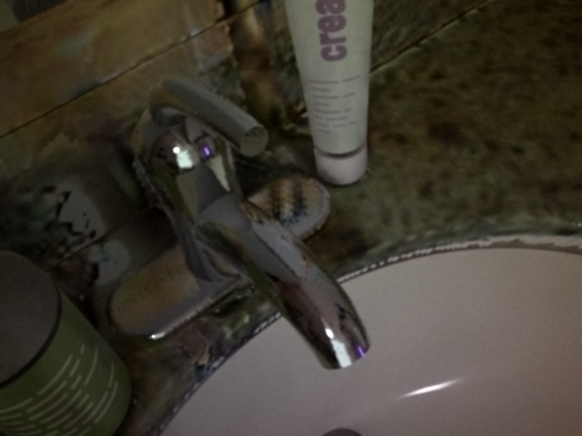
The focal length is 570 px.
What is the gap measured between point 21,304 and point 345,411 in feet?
0.946

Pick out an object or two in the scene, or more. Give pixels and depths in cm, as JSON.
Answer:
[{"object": "white container", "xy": [339, 79], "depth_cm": 31.3}, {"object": "faucet", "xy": [253, 228], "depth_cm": 24.8}]

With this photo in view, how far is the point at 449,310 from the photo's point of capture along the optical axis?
410 mm

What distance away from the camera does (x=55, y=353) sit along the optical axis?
23.0 centimetres

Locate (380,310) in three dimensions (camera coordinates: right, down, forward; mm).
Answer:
(63, 65, 400)

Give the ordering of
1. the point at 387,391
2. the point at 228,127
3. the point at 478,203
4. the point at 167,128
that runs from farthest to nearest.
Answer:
the point at 387,391
the point at 478,203
the point at 167,128
the point at 228,127

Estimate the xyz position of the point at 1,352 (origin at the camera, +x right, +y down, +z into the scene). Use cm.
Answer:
(-10.7, 5.0, 20.8)

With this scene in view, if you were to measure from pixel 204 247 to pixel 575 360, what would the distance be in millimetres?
279

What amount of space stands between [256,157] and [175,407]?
17.6 centimetres

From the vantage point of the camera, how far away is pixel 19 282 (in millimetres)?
219

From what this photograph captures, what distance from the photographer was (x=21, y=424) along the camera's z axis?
0.792 ft

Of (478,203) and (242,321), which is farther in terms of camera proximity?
(478,203)

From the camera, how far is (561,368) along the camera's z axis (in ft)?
1.320

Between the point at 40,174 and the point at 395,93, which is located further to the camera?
the point at 395,93

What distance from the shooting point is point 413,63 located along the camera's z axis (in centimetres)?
44.4

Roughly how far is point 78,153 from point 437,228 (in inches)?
8.58

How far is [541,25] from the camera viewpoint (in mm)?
453

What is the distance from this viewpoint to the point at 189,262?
32.3cm
